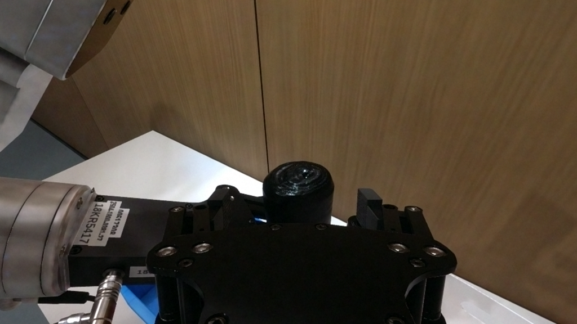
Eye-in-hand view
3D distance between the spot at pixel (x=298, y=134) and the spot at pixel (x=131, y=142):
69cm
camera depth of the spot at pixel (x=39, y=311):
109cm
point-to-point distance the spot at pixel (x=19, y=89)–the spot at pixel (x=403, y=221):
15cm
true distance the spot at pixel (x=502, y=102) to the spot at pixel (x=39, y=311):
168cm
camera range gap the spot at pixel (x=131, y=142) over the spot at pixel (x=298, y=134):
36cm
